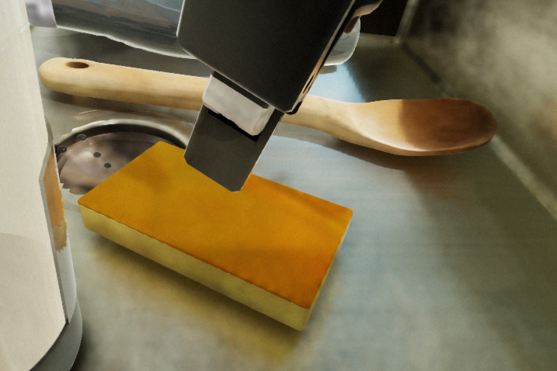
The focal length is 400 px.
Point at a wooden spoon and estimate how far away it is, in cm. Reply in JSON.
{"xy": [384, 126], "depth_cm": 29.2}
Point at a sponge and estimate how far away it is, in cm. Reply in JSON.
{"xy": [272, 233], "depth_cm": 17.8}
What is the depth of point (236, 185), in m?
0.126
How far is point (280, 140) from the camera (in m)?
0.284
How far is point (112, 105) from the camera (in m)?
0.293
